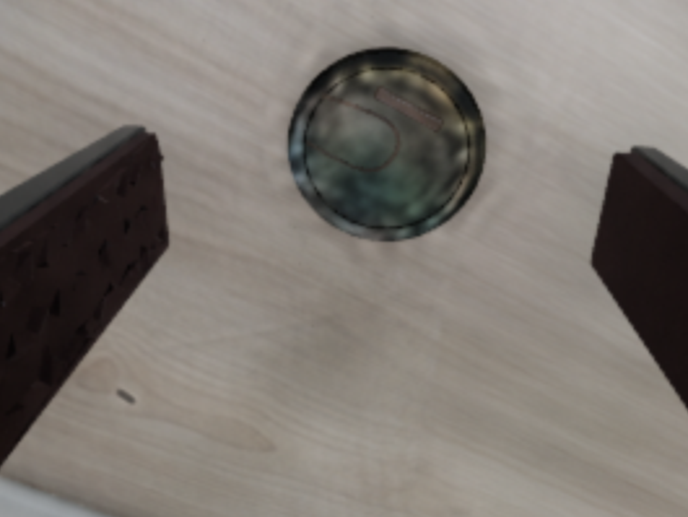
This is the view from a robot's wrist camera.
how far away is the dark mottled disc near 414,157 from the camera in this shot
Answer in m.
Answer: 0.148
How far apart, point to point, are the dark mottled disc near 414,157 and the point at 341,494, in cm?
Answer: 11.9
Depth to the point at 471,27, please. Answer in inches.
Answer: 5.4
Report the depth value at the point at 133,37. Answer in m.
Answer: 0.142
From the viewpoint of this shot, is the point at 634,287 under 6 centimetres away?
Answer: no
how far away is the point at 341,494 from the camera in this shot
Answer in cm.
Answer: 20.4
